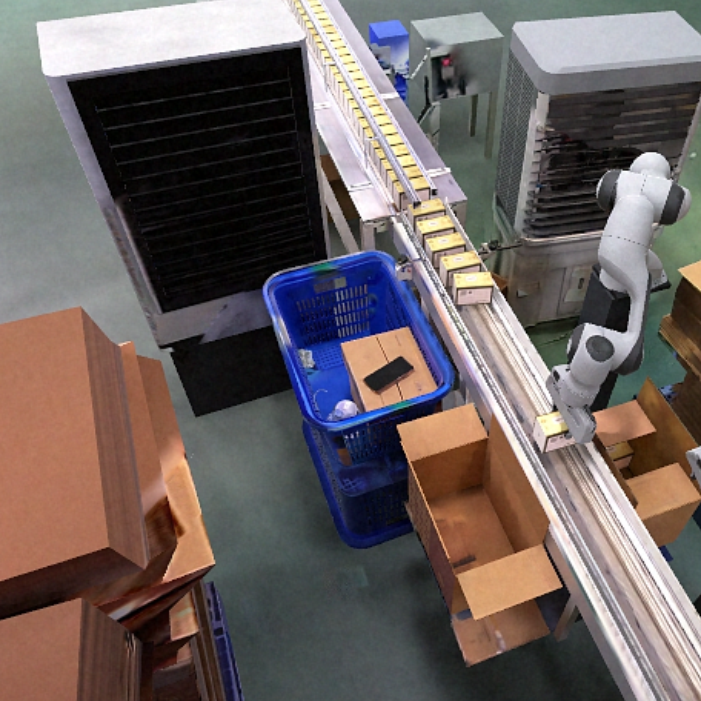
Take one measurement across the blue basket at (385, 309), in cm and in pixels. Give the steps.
Real size ≈ 74.5 cm
Edges: (333, 258), (397, 451)
Apparent size = sqrt((397 - 333)^2 + (451 - 258)^2) = 203 px
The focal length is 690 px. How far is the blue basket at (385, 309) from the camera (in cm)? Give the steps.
Distance = focal length * real size / apparent size = 690 * 74.5 / 203 = 253.2 cm
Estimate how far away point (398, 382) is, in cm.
227.1
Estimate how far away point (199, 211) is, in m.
2.22
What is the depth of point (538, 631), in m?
1.89
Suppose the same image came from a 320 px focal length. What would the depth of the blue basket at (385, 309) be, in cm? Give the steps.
Distance = focal length * real size / apparent size = 320 * 74.5 / 203 = 117.4 cm
